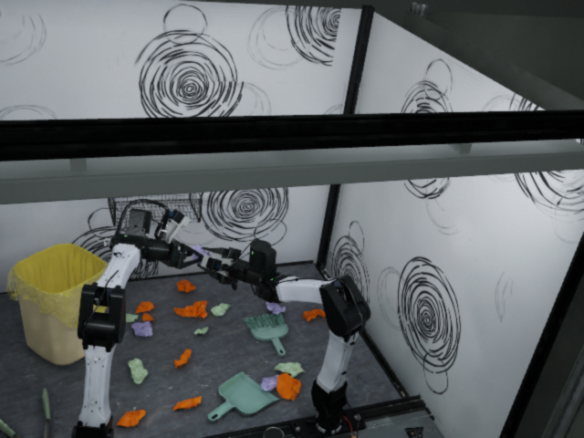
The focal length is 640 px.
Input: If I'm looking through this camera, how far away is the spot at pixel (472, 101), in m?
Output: 1.55 m
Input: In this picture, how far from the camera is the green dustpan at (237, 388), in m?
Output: 1.81 m
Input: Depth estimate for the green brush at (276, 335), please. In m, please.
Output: 2.01 m
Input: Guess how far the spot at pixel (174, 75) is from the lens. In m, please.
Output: 1.90 m
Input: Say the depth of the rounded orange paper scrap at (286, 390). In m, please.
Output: 1.80 m
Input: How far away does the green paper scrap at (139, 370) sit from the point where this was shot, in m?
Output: 1.80 m
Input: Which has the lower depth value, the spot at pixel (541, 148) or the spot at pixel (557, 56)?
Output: the spot at pixel (541, 148)
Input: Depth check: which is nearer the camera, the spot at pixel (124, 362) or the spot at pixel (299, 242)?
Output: the spot at pixel (124, 362)
